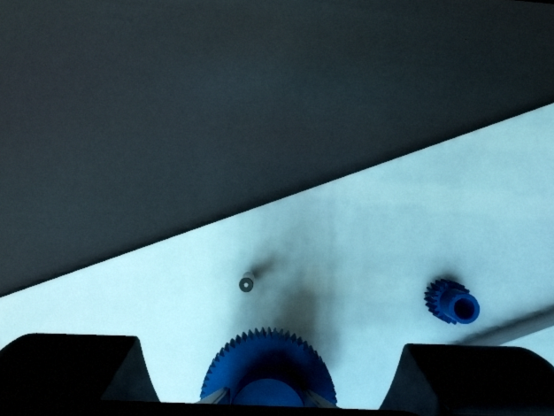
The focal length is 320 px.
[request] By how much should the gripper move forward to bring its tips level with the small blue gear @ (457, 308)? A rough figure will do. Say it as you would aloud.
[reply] Five centimetres
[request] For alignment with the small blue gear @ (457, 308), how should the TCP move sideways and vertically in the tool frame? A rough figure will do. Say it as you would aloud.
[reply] Right eleven centimetres, up one centimetre
